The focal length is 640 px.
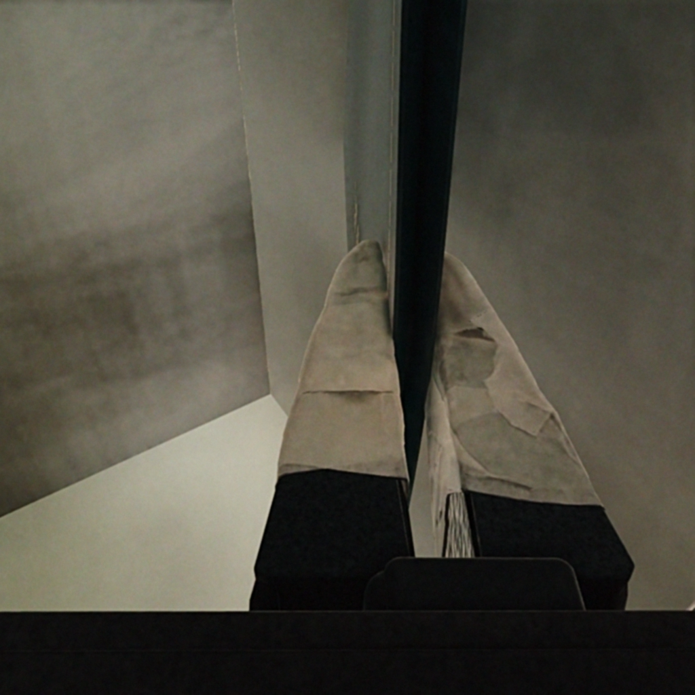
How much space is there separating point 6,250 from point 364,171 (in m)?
0.387

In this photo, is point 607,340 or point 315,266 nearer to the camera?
point 607,340

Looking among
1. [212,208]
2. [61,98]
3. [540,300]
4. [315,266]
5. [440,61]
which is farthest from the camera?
[212,208]

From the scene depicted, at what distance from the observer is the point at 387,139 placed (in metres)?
0.101

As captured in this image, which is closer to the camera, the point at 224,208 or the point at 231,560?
the point at 224,208

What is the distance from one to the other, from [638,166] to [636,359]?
8.6 centimetres

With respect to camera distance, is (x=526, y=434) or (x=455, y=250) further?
(x=455, y=250)

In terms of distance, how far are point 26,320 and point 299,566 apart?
55.6 centimetres

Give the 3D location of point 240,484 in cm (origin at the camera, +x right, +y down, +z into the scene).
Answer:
(-11.8, 15.1, 70.5)

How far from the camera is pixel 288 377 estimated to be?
71.5 cm

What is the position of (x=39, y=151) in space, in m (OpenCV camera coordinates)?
(-0.228, -0.145, 0.471)

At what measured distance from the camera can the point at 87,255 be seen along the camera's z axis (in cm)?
54.4

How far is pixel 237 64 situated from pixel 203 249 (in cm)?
17.1

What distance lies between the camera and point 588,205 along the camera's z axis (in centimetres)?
27.5

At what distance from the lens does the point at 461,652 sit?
5.2cm

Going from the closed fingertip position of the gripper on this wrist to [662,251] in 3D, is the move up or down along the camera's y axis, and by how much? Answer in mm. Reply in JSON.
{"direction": "up", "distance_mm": 25}

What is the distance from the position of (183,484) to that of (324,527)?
0.672 meters

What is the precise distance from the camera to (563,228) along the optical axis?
0.957 ft

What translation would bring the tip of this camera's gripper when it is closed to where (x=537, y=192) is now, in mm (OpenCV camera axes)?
(78, -60, 173)

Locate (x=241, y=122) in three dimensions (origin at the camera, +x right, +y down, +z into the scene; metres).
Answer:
(-0.092, -0.194, 0.549)

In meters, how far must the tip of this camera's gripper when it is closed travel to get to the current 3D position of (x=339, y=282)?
0.019

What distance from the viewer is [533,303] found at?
328 millimetres

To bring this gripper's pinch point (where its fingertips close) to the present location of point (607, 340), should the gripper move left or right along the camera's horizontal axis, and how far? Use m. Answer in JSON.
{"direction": "right", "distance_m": 0.110}

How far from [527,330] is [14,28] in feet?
1.246

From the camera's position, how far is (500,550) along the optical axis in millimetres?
68

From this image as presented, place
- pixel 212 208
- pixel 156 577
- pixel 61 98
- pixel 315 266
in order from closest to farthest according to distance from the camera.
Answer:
pixel 61 98 → pixel 315 266 → pixel 212 208 → pixel 156 577

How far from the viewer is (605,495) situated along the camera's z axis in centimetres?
33.7
